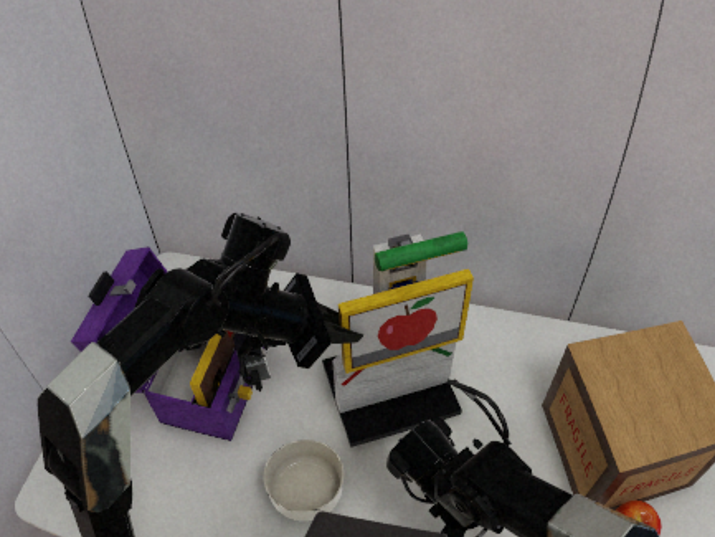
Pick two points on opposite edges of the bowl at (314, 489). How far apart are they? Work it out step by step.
Actual size ≈ 11.3 cm
Edge pixels: (264, 479), (343, 479)
Size in the image = 343 - 264 = 79 px
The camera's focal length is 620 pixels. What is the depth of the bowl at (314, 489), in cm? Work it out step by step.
Distance from the camera = focal length · actual size / size in the image = 620 · 11.3 / 79 = 88.7 cm
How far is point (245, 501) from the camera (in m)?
0.871
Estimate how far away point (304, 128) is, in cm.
91.8
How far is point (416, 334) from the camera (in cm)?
79.7
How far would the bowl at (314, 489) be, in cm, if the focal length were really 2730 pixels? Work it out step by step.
Distance from the camera = focal length · actual size / size in the image = 2730 · 11.3 / 79 = 390.5 cm
